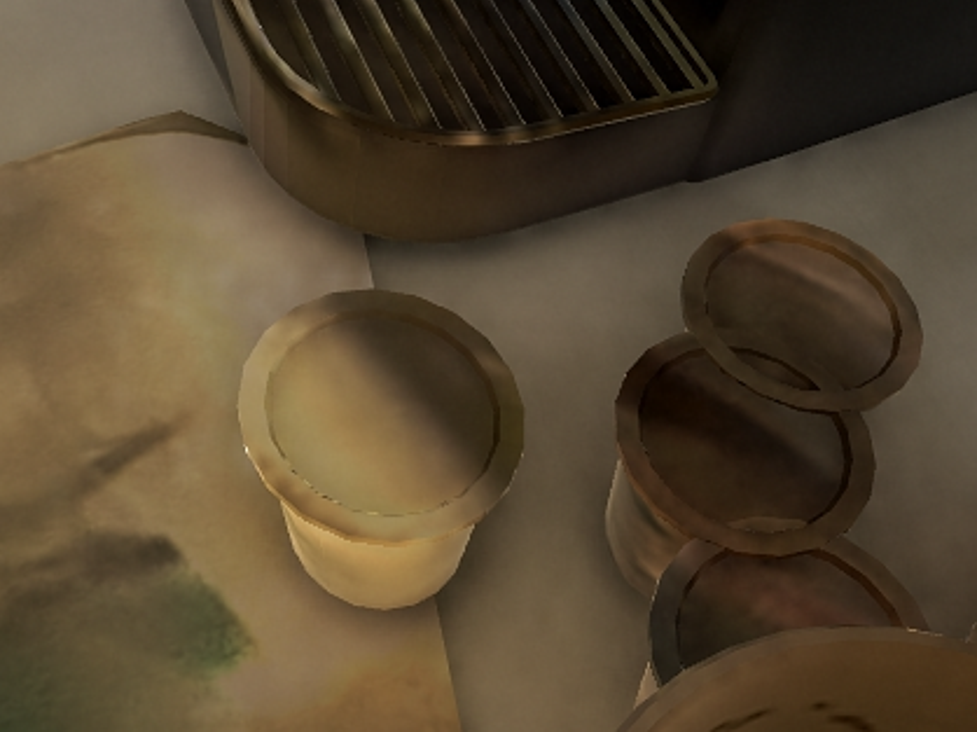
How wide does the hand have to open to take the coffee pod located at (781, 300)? Roughly 5.3 centimeters.
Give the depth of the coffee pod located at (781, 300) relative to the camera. I'd estimate 27.0 centimeters.
